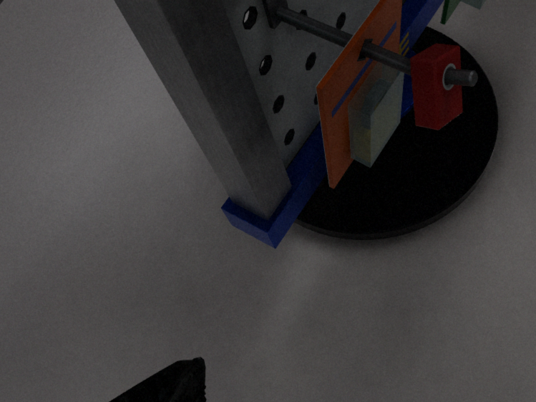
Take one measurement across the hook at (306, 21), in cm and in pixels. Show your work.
Physical size: about 2.9 cm
Edges: (264, 10), (343, 31)
Apparent size = sqrt((343 - 264)^2 + (31 - 10)^2) = 82 px
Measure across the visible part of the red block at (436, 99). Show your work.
Physical size: about 2.9 cm
Edges: (434, 43), (438, 130)
Apparent size = sqrt((438 - 434)^2 + (130 - 43)^2) = 87 px
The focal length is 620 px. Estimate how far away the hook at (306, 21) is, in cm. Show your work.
Distance = focal length * physical size / apparent size = 620 * 2.9 / 82 = 21.9 cm
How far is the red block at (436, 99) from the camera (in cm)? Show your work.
Distance = focal length * physical size / apparent size = 620 * 2.9 / 87 = 20.7 cm
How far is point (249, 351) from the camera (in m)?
0.313
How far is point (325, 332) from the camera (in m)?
0.314
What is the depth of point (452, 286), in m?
0.319
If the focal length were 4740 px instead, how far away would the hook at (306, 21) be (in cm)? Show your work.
Distance = focal length * physical size / apparent size = 4740 * 2.9 / 82 = 167.6 cm
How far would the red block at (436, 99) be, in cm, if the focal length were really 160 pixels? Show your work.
Distance = focal length * physical size / apparent size = 160 * 2.9 / 87 = 5.3 cm
